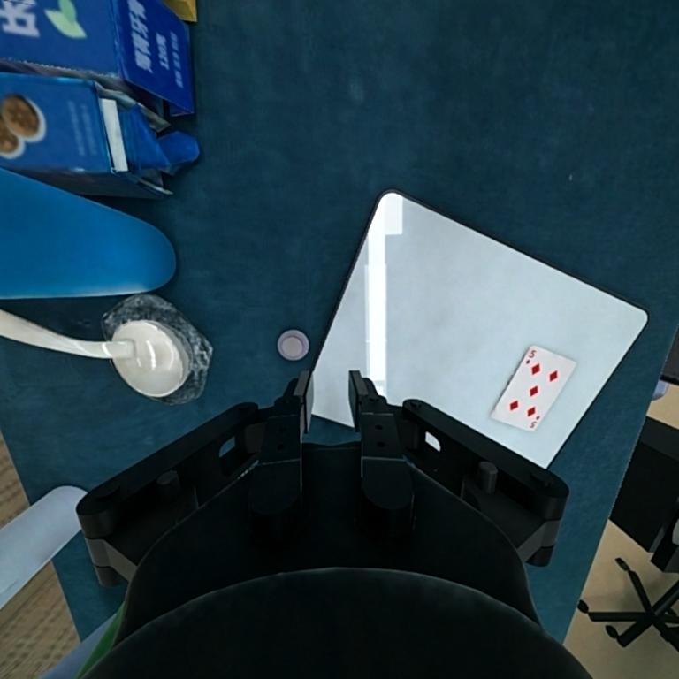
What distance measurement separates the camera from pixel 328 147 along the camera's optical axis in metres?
0.200

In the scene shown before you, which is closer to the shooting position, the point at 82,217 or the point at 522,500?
the point at 522,500

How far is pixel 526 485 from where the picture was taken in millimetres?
66

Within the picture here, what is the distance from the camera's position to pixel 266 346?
0.238 m

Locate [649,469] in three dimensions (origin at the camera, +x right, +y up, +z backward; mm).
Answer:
(444, -187, -341)

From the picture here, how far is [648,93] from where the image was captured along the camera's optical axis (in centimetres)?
20.0

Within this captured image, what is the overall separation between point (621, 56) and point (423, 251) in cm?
21.4

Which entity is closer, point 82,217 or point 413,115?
point 82,217

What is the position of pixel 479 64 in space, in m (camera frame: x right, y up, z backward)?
(0.112, 0.220, -0.190)

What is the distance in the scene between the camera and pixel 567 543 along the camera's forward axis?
0.321 meters

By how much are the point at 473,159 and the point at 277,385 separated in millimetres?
276

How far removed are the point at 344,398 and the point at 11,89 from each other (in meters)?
0.309

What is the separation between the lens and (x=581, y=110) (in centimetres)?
20.1

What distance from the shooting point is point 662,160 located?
21.3 centimetres

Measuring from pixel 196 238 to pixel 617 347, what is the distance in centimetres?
43.0

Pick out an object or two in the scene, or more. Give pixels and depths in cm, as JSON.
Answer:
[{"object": "white disc", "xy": [297, 349], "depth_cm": 22.8}, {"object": "playing card", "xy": [530, 399], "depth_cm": 25.5}, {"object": "white ladle", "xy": [161, 372], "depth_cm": 23.0}]

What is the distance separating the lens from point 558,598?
1.135 feet

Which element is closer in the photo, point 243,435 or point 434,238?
point 243,435
